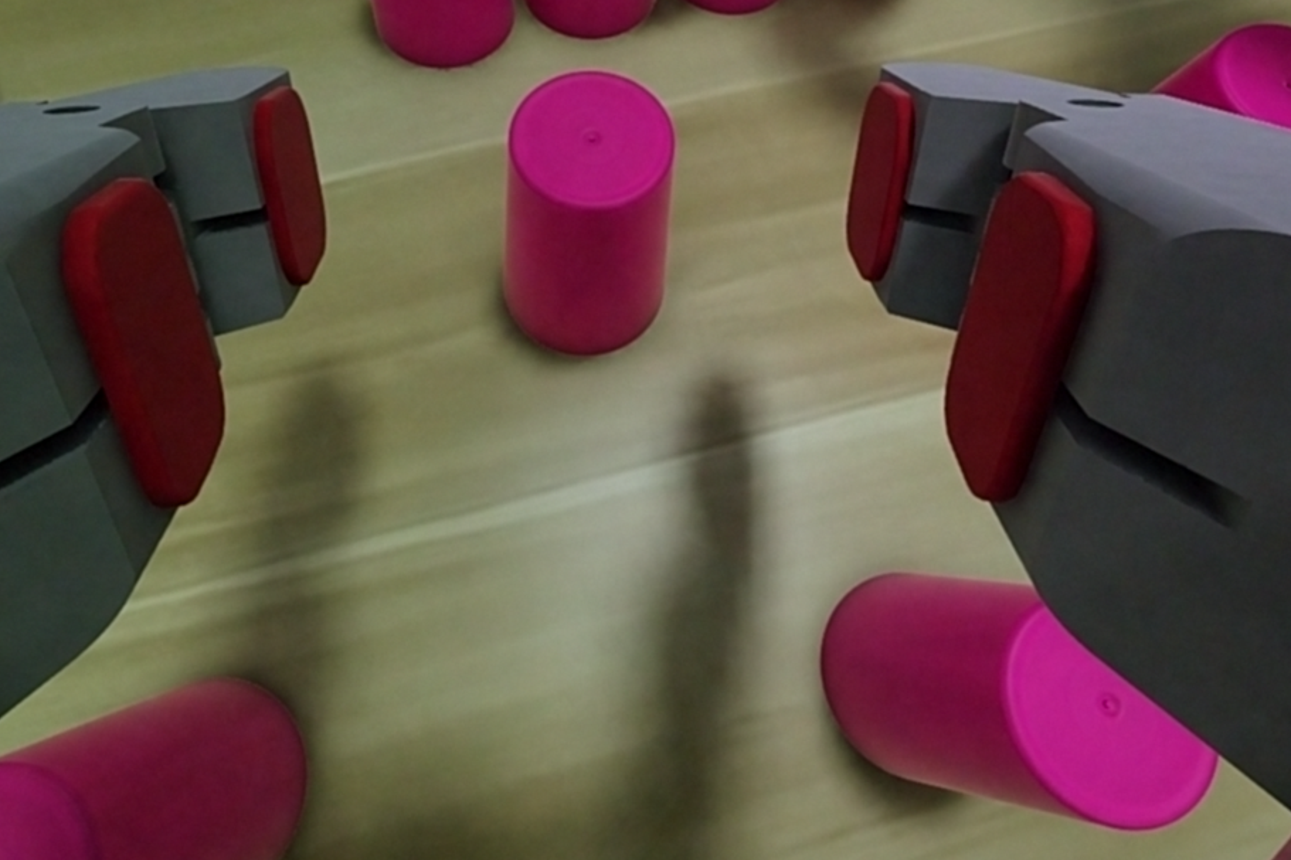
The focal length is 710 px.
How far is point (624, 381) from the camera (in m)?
0.250
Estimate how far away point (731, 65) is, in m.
0.299
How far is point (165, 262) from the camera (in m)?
0.071
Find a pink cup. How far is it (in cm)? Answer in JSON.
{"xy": [601, 126], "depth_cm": 18.5}
